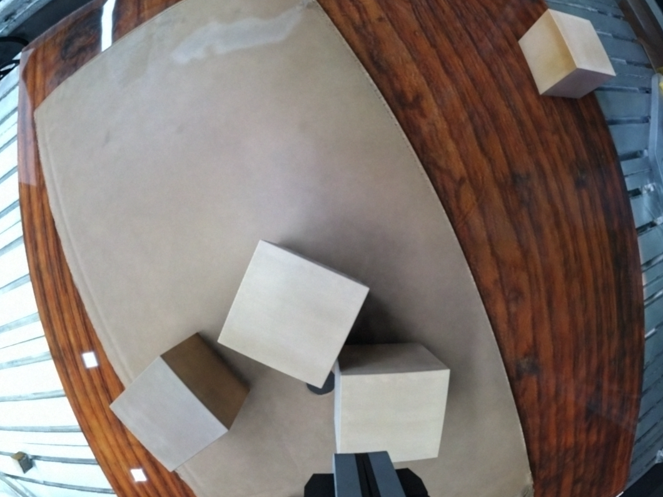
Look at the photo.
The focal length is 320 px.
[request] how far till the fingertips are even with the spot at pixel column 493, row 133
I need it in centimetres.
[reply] 16.4
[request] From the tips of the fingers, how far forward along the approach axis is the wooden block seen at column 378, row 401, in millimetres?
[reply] 93
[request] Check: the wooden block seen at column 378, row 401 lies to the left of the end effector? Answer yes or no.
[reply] No.
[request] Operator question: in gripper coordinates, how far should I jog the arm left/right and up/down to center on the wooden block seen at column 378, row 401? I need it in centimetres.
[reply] right by 2.4; down by 2.2
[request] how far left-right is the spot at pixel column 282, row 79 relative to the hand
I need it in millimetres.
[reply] left by 34
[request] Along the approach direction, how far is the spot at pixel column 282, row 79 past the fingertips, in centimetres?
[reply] 16.2
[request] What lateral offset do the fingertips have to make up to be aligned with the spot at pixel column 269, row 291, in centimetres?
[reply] left by 3.3
